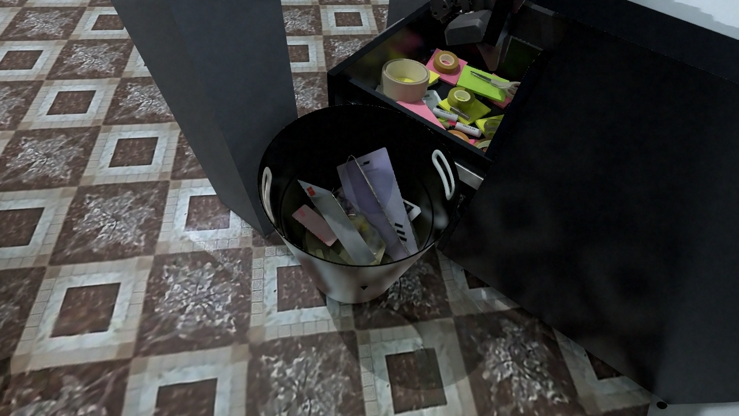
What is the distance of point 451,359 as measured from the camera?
2.066 feet

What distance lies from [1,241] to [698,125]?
1.101 m

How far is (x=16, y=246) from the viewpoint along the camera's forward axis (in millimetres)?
683

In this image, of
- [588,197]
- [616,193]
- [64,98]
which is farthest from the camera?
[64,98]

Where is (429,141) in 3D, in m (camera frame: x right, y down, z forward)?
(0.094, -0.103, 0.537)

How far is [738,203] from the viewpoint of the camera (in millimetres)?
316

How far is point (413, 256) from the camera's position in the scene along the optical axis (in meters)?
0.416

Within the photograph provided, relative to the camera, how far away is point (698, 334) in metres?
0.443

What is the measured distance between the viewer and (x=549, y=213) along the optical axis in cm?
46.0

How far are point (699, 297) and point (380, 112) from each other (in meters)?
0.477

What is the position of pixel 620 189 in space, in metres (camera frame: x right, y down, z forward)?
(0.276, -0.021, 0.377)

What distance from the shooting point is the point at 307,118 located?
53.0cm

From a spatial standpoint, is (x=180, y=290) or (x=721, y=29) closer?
(x=721, y=29)

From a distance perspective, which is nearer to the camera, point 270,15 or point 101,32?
point 270,15

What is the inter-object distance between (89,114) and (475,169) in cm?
97.2

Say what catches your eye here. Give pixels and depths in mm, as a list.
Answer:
- large cream tape roll (421, 84): 625 mm
- small yellow tape roll (467, 96): 685 mm
- grey packaging (324, 196): 563 mm
- purple packaging (372, 189): 569 mm

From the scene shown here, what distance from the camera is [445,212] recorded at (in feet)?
1.620

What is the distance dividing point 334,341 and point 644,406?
1.857 ft
